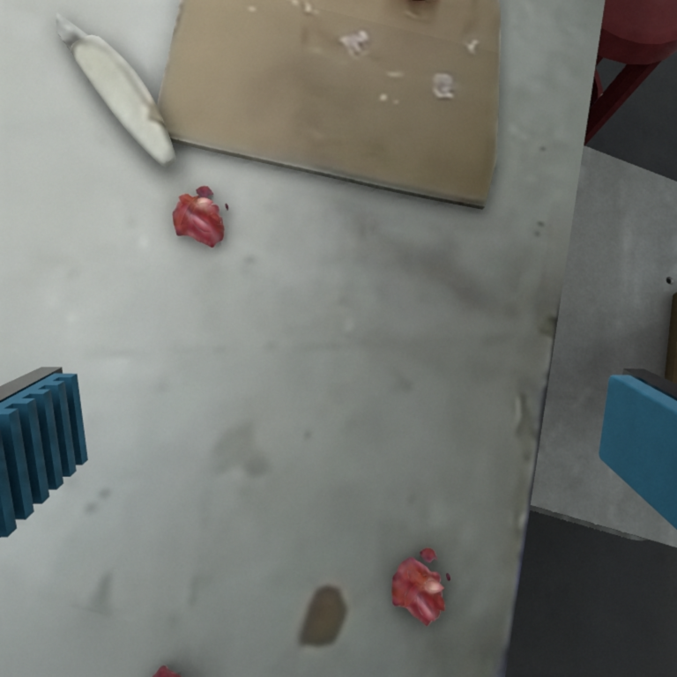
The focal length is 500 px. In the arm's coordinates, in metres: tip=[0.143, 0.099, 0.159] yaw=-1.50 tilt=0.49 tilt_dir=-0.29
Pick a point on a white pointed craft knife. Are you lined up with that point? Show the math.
White pointed craft knife: pixel (132, 97)
Going straight down, the gripper lands at: (288, 434)
Offset right in the image ≈ -0.066 m
Offset up in the image ≈ 0.130 m
Image right, in the arm's axes = (cos(yaw), sin(yaw)) = (cos(-1.50), sin(-1.50)) = (0.071, -0.997)
Image up, in the arm's axes = (-sin(yaw), cos(yaw)) = (0.997, 0.071)
Move = offset right · image right + offset up · image up = -0.066 · (0.071, -0.997) + 0.130 · (0.997, 0.071) = (0.125, 0.075) m
Target = tip + move = (0.143, 0.099) + (0.125, 0.075) = (0.268, 0.174) m
Distance to move = √(0.125² + 0.075²) = 0.146 m
Lined up (within 0.02 m)? 0.146 ≥ 0.02, so no
